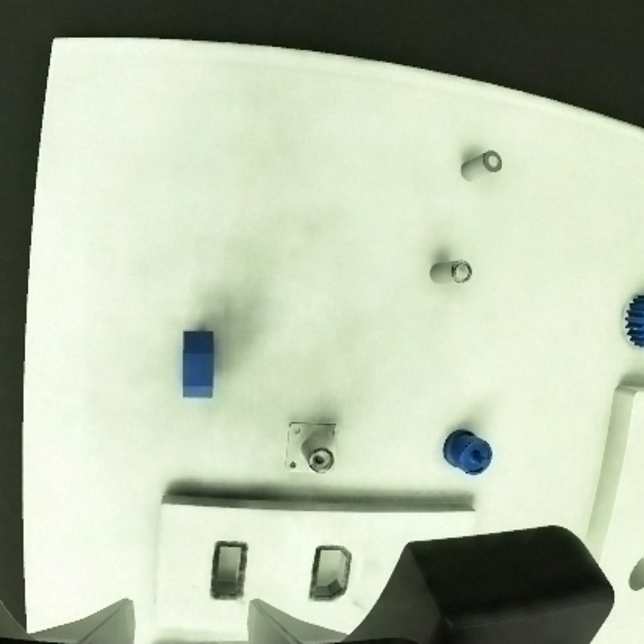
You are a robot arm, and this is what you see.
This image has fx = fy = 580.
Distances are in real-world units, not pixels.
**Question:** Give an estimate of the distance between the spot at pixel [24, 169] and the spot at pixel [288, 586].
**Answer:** 7.0 inches

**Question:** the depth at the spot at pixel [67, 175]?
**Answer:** 7.0 inches

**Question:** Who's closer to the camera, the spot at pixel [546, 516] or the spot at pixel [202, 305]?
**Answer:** the spot at pixel [202, 305]

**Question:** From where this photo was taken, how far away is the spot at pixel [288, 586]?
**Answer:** 7.5 inches

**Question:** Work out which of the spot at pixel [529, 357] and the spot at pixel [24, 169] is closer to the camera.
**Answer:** the spot at pixel [24, 169]

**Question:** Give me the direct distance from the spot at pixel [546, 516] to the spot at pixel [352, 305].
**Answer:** 4.8 inches

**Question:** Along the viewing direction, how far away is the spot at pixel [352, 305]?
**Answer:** 7.9 inches

